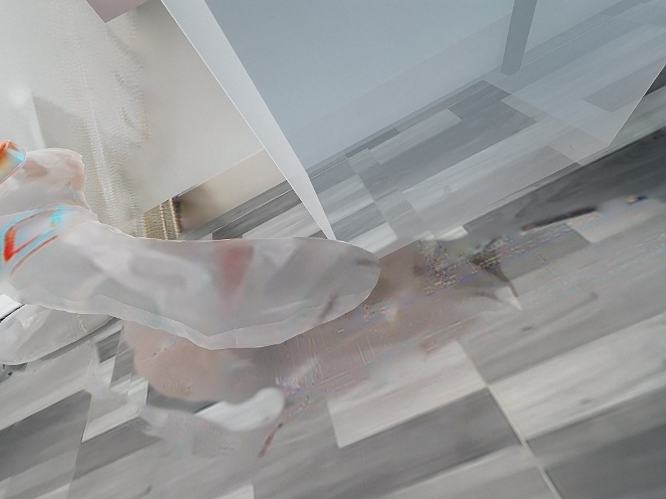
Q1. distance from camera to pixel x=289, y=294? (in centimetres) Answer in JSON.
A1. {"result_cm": 12.1}

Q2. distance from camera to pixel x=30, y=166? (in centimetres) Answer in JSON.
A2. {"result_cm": 24.9}

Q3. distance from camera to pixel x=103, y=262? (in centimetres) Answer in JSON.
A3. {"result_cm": 15.0}

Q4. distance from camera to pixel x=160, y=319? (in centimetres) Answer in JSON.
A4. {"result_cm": 13.4}

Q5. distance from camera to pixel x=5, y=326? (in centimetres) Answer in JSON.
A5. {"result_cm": 53.9}

